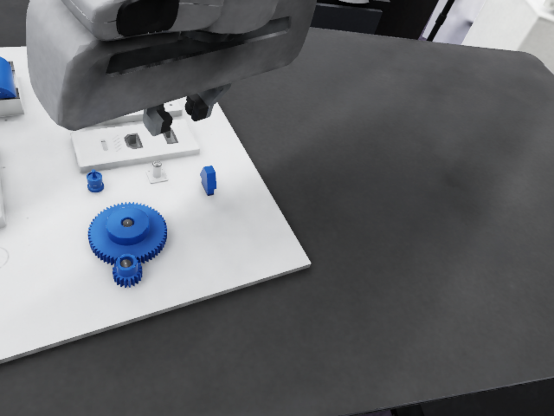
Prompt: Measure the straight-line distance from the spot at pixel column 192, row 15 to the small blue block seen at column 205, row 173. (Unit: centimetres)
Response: Measured in 3D, the distance from the spot at pixel column 192, row 15 to the small blue block seen at column 205, row 173 is 20.0 cm.

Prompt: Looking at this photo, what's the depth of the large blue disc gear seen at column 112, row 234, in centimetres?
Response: The large blue disc gear seen at column 112, row 234 lies at roughly 35.1 cm from the camera.

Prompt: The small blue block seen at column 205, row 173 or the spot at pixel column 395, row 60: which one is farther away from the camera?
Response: Looking at the small blue block seen at column 205, row 173 and the spot at pixel column 395, row 60, the one further back is the spot at pixel column 395, row 60.

